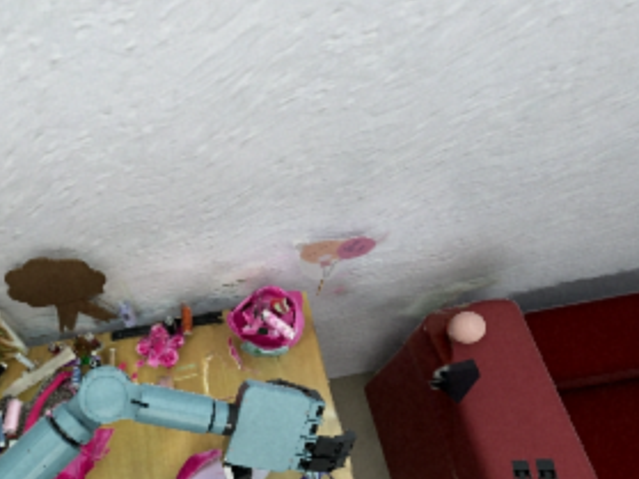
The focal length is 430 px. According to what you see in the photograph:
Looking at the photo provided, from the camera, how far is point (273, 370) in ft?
2.62

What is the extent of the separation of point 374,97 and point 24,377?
760 millimetres

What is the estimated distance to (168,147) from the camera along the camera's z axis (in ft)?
1.82

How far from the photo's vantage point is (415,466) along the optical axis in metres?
1.14

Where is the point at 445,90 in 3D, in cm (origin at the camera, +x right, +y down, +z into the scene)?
(12.6, -16.0, 65.8)

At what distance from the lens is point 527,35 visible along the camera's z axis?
2.100ft

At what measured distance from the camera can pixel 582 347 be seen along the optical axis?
113.8cm

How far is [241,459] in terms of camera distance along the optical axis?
47.6 centimetres

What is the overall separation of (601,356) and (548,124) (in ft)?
2.06

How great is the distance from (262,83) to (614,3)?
38.4cm

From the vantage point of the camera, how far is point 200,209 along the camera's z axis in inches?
25.89

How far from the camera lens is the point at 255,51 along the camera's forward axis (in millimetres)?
514

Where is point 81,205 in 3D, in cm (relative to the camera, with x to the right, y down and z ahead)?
(-34.1, -4.9, 56.5)

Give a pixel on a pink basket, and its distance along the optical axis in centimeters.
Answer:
(250, 338), 70.6 centimeters
